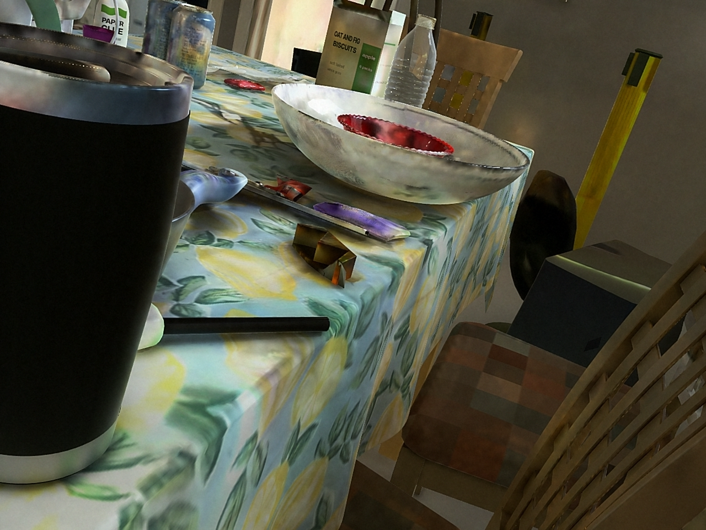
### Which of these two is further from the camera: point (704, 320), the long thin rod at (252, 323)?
point (704, 320)

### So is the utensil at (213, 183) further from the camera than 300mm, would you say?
Yep.

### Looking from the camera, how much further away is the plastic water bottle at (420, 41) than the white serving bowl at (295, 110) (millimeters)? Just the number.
244

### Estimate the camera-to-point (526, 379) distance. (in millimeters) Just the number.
1157

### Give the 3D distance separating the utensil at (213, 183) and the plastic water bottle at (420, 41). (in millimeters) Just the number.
513

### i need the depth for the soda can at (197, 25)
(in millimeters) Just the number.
1023

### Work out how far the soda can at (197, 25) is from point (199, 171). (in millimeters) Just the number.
548

